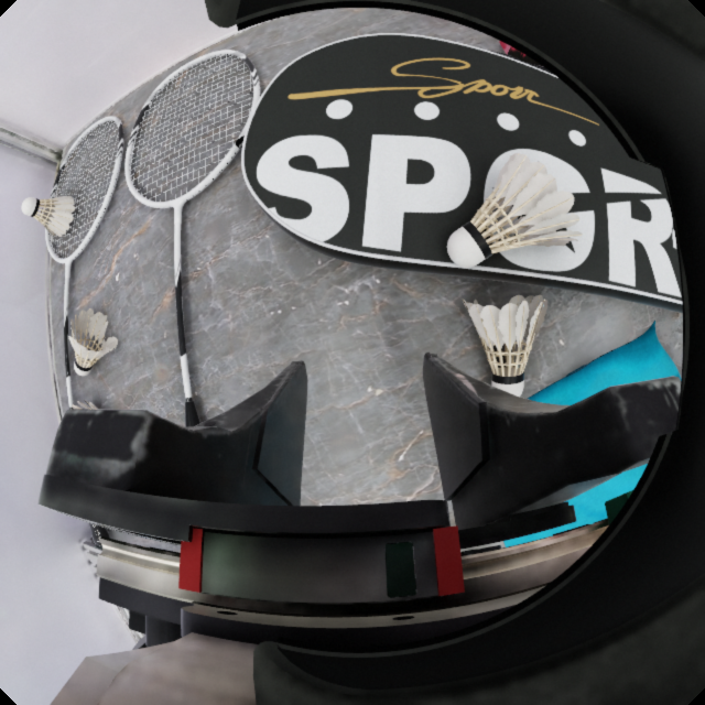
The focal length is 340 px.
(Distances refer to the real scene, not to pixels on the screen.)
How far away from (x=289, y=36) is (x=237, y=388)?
427 millimetres

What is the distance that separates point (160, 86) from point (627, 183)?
0.560 m

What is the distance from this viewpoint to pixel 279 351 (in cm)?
29.3

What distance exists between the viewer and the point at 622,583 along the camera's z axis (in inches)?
0.42

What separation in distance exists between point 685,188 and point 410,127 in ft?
0.887

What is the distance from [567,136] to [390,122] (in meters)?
0.149

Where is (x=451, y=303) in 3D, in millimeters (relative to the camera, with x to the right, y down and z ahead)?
(80, -40, 264)

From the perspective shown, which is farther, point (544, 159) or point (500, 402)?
point (544, 159)

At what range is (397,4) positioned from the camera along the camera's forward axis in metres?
0.009

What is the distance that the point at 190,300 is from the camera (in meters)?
0.310

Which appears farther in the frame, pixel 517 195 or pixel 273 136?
pixel 273 136

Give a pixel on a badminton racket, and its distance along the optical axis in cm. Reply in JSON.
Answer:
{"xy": [190, 418], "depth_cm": 29.4}

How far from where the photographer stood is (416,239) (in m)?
0.223

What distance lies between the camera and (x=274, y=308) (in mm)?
292

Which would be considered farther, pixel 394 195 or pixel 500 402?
pixel 394 195

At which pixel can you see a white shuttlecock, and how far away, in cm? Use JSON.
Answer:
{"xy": [517, 324], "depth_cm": 20.5}

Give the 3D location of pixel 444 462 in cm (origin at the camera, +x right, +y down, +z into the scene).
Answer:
(3.6, 4.3, 12.4)

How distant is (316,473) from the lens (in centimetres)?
29.2

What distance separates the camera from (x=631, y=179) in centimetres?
18.6
